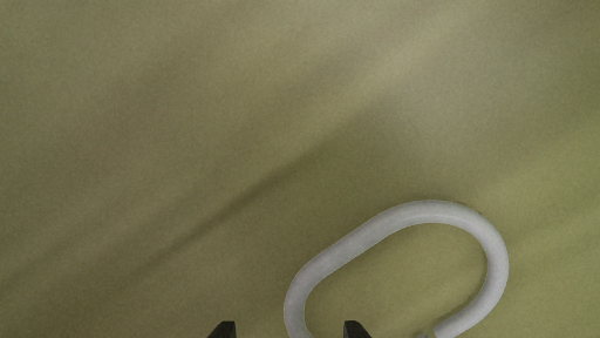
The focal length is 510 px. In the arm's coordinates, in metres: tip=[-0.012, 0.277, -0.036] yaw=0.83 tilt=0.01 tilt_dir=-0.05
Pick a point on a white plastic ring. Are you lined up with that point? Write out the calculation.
White plastic ring: pixel (484, 299)
Spot straight below the gripper: (290, 316)
Gap right in the picture ≈ 0.045 m
Gap up in the picture ≈ 0.004 m
Picture right, in the arm's axes = (cos(yaw), sin(yaw)) = (cos(0.83), sin(0.83)) = (0.675, 0.738)
Picture up, in the arm's axes = (-sin(yaw), cos(yaw)) = (-0.738, 0.675)
Move = gap right · picture right + gap up · picture up = 0.045 · (0.675, 0.738) + 0.004 · (-0.738, 0.675) = (0.027, 0.036) m
Target = tip + move = (-0.012, 0.277) + (0.027, 0.036) = (0.015, 0.313) m
Distance to move = √(0.027² + 0.036²) = 0.045 m
Lined up (within 0.02 m)? 0.045 ≥ 0.02, so no
